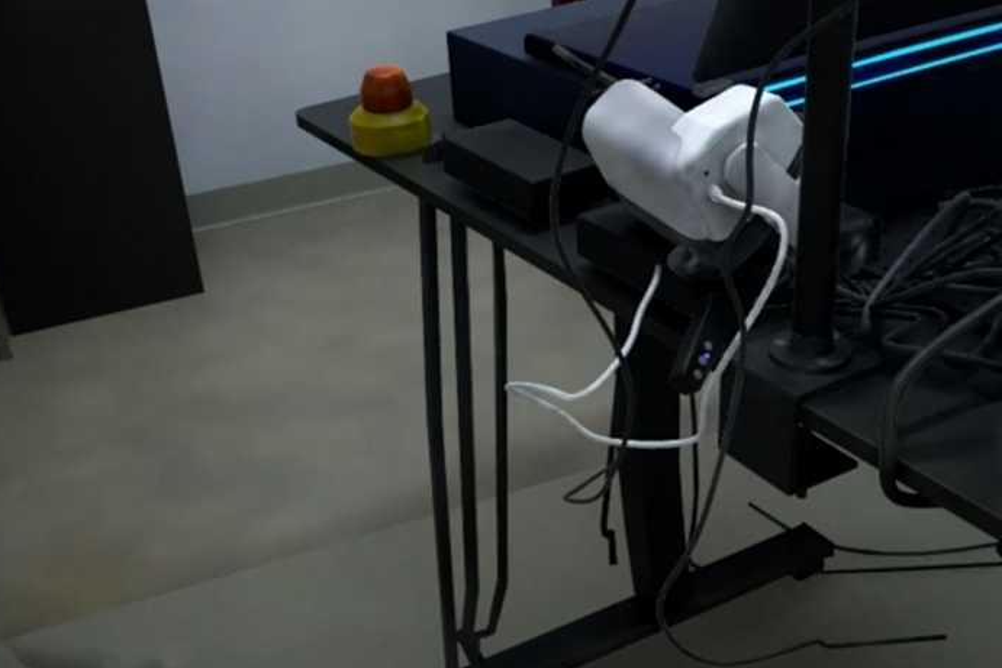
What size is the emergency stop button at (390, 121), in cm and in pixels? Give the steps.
True size ≈ 9.4 cm
Endpoints: (390, 65), (390, 156)
Size in pixels = 156 − 65 = 91 px
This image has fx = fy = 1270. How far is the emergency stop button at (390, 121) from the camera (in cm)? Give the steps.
Distance from the camera = focal length × true size / size in pixels = 1270 × 9.4 / 91 = 131.2 cm
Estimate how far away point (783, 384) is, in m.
0.840
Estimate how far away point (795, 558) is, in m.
1.847
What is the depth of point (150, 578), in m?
2.039
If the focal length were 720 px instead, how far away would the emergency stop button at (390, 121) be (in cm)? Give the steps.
Distance from the camera = focal length × true size / size in pixels = 720 × 9.4 / 91 = 74.4 cm
